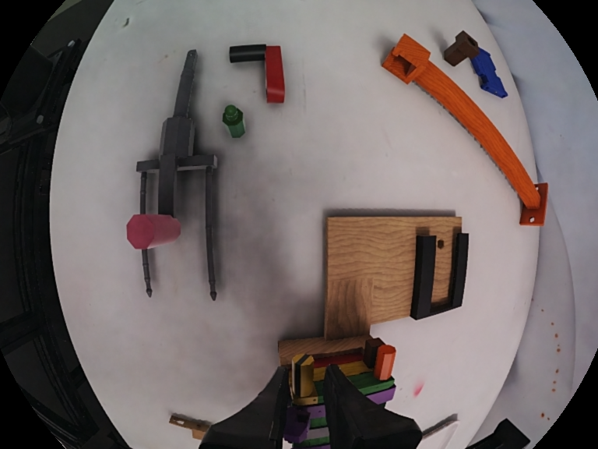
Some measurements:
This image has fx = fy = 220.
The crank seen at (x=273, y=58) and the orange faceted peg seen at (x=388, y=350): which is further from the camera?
crank

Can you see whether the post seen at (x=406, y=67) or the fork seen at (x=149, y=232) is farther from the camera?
post

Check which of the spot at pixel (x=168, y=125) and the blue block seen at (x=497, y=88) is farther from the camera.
blue block seen at (x=497, y=88)

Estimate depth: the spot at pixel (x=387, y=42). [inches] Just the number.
7.0

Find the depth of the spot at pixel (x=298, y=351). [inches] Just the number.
5.8

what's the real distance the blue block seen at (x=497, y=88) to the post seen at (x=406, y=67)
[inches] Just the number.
7.3

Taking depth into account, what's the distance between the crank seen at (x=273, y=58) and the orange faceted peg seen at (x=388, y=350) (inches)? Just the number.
8.9

